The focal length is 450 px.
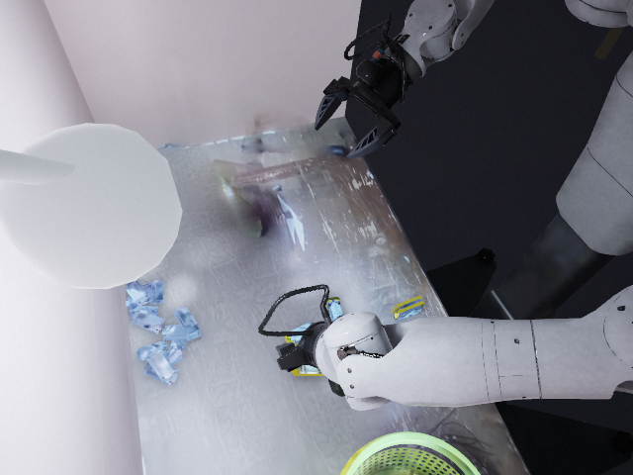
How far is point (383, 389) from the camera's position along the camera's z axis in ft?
1.650

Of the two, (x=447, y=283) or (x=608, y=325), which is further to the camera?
(x=447, y=283)

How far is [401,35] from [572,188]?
0.382 metres

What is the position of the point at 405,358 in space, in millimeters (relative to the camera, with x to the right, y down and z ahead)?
(96, 131, 490)

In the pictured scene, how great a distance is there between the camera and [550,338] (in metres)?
0.455

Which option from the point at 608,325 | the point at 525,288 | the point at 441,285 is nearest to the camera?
the point at 608,325

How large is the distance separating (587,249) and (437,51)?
1.403ft

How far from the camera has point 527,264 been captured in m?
0.929

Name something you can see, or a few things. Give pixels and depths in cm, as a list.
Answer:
- green basket (460,459): 66.8 cm

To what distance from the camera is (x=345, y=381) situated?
0.519 m

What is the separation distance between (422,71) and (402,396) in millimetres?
542

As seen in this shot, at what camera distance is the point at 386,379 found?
0.499 metres

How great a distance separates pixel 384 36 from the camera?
28.07 inches

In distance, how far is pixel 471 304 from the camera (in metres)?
1.688

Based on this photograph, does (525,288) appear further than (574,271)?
Yes

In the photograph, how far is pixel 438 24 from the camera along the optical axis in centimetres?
72.9

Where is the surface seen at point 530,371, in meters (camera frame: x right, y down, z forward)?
(0.214, 0.134, 0.453)

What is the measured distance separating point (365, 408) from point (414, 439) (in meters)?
0.202
